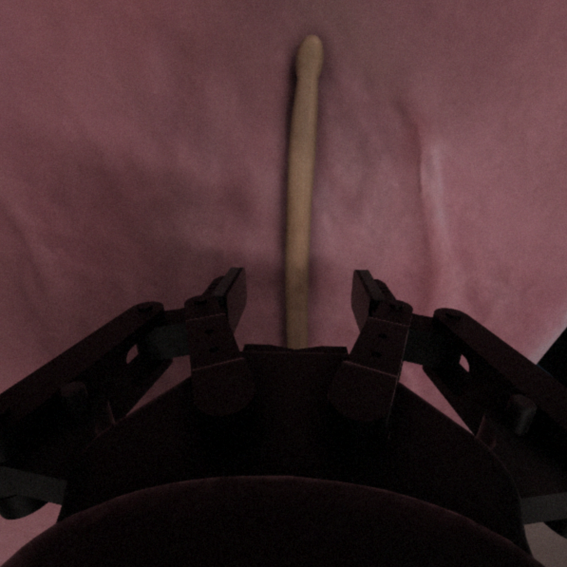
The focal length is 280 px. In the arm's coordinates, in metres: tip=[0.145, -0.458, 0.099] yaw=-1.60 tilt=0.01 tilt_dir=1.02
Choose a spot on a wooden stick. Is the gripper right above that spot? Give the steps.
Wooden stick: at (300, 126)
Where the gripper would land: (299, 267)
Gap right in the picture ≈ 0.000 m
Gap up in the picture ≈ 0.079 m
Picture right, in the arm's axes = (cos(yaw), sin(yaw)) = (cos(-1.60), sin(-1.60)) = (-0.029, -1.000)
Picture up, in the arm's axes = (-sin(yaw), cos(yaw)) = (1.000, -0.029)
Move = gap right × picture right + gap up × picture up = 0.000 × (-0.029, -1.000) + 0.079 × (1.000, -0.029) = (0.079, -0.002) m
New position = tip + move = (0.145, -0.458) + (0.079, -0.002) = (0.224, -0.460) m
Distance to move = √(0.079² + (-0.002)²) = 0.079 m
Lined up (within 0.02 m)? 0.079 ≥ 0.02, so no
